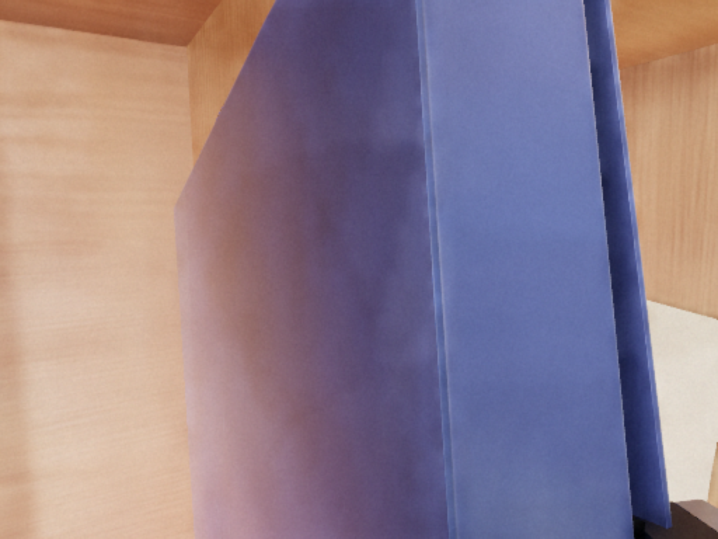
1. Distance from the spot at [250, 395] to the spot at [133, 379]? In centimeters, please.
32 cm
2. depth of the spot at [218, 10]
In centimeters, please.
34 cm
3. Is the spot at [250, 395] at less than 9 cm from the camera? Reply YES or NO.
NO
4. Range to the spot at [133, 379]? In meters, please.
0.42 m
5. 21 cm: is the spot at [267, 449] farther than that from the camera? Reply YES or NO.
NO
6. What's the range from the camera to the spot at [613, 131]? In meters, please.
0.08 m
